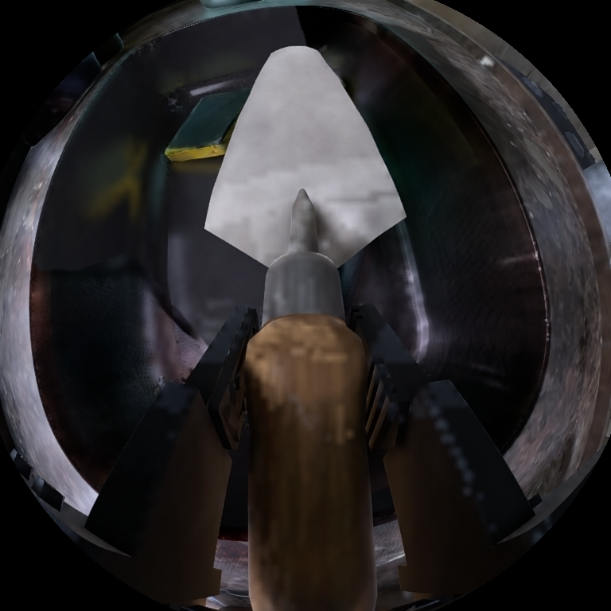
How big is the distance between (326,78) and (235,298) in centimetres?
18.8

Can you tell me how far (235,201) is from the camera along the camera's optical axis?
0.341ft

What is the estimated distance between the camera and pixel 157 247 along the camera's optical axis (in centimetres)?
18.7

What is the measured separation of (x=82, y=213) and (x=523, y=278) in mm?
297

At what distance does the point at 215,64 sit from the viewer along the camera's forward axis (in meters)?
0.16

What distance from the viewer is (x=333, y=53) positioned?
0.536ft

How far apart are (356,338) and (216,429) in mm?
31

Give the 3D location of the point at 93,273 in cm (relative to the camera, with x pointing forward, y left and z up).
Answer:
(12.1, 16.3, 2.5)

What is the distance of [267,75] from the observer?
0.10 m

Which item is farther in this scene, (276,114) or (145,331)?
(145,331)

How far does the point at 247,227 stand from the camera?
4.10 inches

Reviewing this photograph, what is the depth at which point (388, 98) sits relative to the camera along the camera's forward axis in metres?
0.15

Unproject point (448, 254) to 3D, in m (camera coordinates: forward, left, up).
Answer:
(0.148, -0.109, 0.039)

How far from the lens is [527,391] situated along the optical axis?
0.07m

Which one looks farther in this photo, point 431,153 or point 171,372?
point 171,372

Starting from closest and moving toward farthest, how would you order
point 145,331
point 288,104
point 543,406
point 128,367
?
1. point 543,406
2. point 288,104
3. point 128,367
4. point 145,331

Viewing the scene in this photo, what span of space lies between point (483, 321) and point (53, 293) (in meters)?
0.28

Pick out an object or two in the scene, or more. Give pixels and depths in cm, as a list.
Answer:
- trowel (303, 205): 9.3 cm
